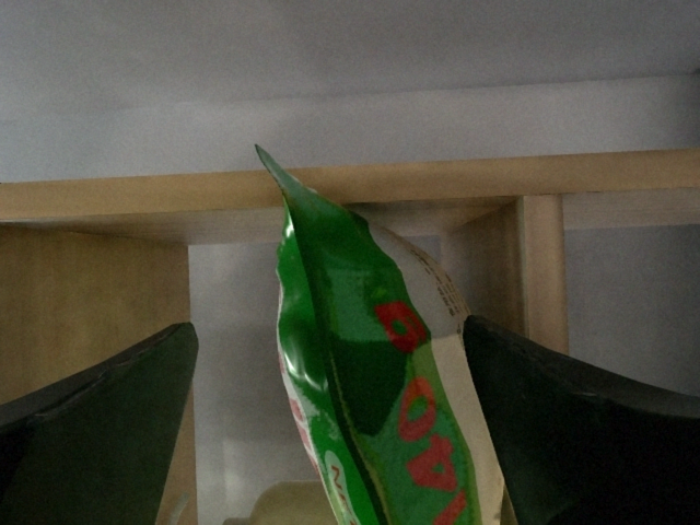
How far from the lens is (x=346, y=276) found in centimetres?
13.8

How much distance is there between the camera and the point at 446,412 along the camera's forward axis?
0.158 metres

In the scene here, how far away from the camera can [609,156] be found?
0.522 feet

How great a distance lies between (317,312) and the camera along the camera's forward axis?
0.402ft

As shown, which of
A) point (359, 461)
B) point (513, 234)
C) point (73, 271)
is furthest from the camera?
point (73, 271)

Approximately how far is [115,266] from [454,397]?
0.673 feet

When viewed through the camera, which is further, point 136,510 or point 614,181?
point 614,181

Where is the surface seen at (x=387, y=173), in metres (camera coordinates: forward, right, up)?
(0.163, 0.013, 0.032)

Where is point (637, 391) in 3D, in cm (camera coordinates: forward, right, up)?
(8.3, 5.2, -2.3)

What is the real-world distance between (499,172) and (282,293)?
3.50 inches

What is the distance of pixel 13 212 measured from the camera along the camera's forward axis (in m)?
0.170

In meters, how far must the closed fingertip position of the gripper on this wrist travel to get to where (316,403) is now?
0.032

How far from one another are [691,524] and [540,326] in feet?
0.333

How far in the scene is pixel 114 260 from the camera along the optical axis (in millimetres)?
263

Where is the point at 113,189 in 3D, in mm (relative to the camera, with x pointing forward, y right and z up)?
(168, -87, 27)

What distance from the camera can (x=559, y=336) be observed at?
0.160 meters

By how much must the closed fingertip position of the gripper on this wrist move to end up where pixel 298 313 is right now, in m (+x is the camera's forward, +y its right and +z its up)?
(0.002, -0.011, -0.003)

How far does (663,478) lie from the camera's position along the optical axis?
6.7 cm

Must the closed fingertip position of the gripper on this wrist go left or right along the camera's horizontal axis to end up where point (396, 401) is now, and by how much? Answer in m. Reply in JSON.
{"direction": "right", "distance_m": 0.020}

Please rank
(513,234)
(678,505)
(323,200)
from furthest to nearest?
(513,234)
(323,200)
(678,505)

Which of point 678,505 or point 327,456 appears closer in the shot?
point 678,505

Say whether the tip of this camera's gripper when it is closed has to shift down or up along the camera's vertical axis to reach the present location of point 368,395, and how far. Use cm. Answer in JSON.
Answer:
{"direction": "down", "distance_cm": 2.6}

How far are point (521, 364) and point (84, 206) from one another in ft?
0.517

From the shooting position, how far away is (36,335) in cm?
20.1

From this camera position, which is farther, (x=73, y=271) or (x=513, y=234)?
(x=73, y=271)

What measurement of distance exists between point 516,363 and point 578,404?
0.083 feet

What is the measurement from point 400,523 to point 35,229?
0.192 meters
